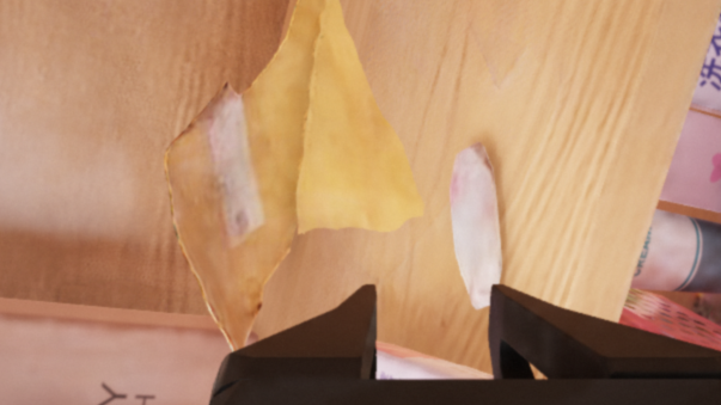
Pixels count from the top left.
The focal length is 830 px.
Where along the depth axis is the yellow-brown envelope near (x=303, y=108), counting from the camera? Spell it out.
Three hundred ninety-eight millimetres
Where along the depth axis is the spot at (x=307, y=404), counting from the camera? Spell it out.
One hundred five millimetres
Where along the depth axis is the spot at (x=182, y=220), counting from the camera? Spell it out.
Three hundred thirty-seven millimetres
